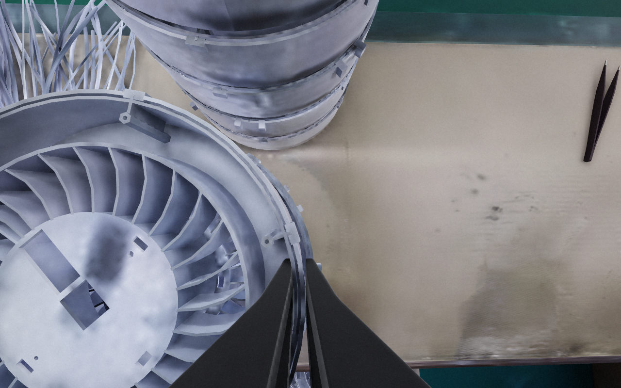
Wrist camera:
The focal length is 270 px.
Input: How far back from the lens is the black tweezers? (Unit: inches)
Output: roughly 11.9 inches
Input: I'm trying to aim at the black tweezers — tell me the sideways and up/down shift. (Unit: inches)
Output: right 13.1 inches, up 0.7 inches
